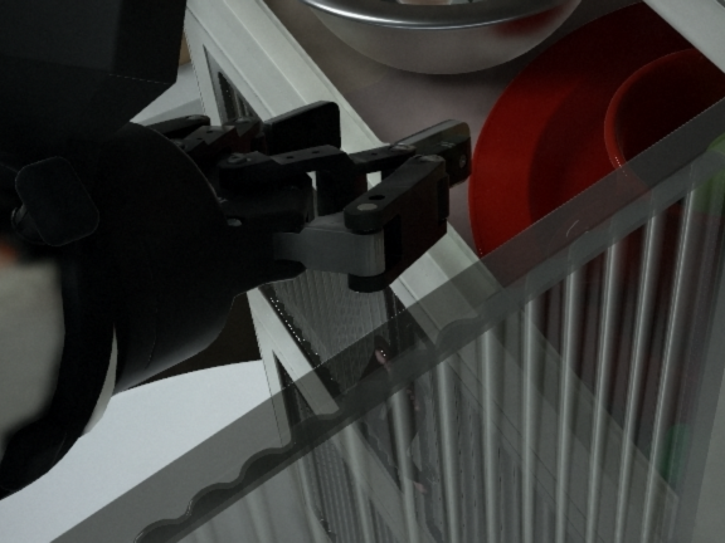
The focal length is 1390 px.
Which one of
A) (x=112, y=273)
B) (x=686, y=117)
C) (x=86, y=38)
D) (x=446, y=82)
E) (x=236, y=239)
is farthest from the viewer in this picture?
(x=446, y=82)

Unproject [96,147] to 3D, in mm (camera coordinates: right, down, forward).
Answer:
(-67, -31, 353)

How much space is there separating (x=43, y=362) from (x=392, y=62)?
32.6 cm

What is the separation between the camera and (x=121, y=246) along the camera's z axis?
14.39 inches

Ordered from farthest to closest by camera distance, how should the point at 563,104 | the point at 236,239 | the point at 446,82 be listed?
the point at 446,82, the point at 563,104, the point at 236,239

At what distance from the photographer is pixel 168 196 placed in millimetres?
382

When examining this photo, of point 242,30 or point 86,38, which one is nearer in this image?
point 86,38

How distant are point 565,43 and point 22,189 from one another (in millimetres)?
348

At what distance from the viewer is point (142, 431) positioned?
1191mm

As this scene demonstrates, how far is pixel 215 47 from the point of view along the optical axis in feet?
2.284

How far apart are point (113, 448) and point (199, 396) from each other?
8.5 cm

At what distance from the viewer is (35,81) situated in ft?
1.116

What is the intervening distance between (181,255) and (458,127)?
0.139m

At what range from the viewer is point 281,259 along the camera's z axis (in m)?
0.413

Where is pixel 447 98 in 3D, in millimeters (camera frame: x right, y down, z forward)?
(40, -81, 644)

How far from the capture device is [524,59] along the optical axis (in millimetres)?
656

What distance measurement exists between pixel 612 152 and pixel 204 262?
176mm

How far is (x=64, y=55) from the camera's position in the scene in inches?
12.97

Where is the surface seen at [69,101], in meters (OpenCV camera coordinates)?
(-0.070, -0.041, 0.336)

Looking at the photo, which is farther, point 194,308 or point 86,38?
point 194,308

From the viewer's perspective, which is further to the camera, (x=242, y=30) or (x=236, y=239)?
(x=242, y=30)

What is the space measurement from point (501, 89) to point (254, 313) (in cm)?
32.7

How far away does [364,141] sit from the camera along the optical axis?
577 millimetres
